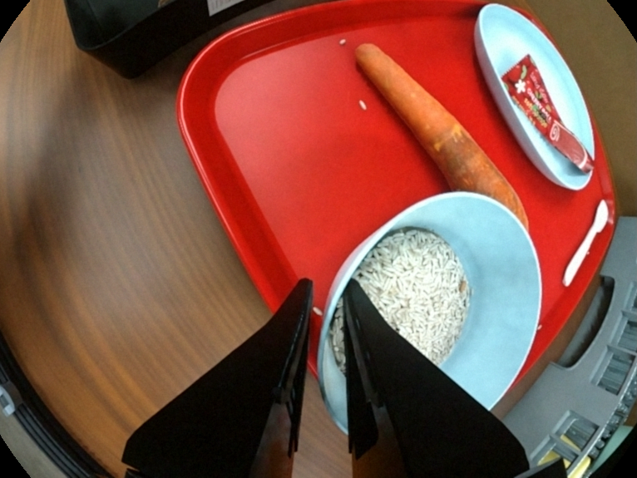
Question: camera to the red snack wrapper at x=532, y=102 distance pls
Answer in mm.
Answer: 142

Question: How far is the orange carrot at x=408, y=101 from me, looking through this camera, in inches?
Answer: 4.5

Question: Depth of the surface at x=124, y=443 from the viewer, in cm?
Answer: 11.1

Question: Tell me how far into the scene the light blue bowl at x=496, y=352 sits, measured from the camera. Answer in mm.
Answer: 114

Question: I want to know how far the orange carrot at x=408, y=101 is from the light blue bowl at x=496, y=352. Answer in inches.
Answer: 5.8

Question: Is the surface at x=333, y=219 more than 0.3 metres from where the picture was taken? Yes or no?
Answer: No.

